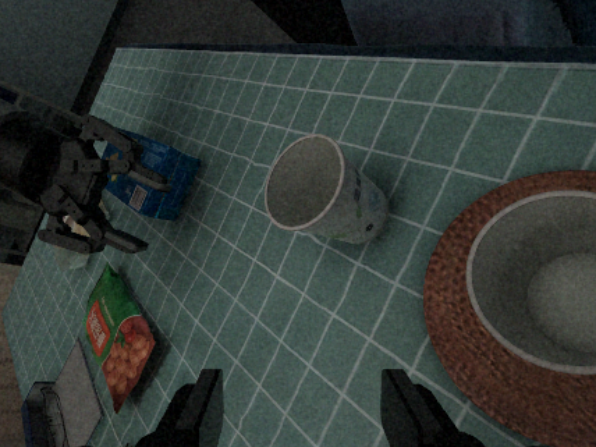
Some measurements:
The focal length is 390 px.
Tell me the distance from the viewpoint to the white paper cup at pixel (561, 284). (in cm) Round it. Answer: approximately 22 centimetres
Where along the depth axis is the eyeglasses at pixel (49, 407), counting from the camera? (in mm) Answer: approximately 581 millimetres
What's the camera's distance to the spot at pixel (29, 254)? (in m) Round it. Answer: approximately 0.89 metres
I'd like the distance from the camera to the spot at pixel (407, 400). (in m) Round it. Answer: approximately 0.12 metres
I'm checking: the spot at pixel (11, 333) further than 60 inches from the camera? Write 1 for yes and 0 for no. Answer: 0
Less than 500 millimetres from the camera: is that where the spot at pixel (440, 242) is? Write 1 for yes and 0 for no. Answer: 1
